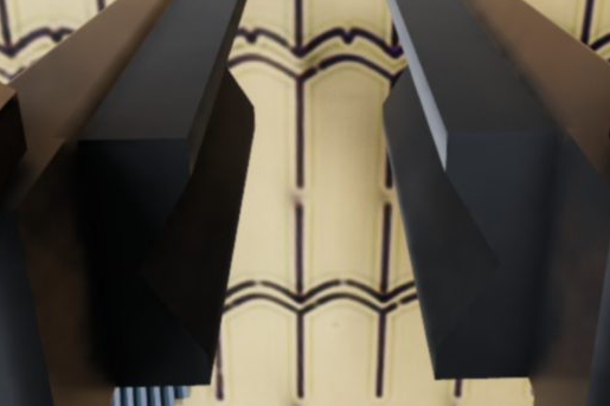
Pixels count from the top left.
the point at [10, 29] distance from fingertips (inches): 2.5
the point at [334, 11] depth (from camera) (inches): 5.5
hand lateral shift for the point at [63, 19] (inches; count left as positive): 1.7
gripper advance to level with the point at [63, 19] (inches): 1.3
